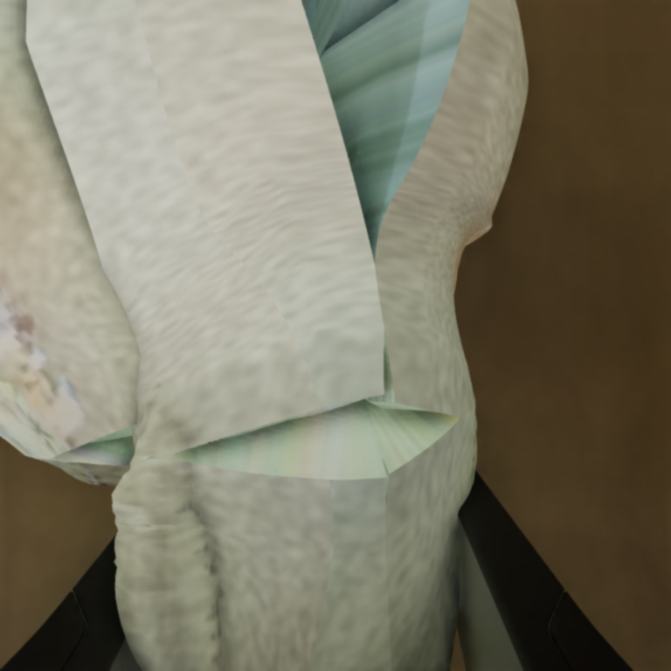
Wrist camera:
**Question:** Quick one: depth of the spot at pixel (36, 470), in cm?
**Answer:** 18.7 cm

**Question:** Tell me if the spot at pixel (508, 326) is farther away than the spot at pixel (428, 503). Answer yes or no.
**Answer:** yes

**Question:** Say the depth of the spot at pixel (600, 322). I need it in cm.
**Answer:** 19.1 cm

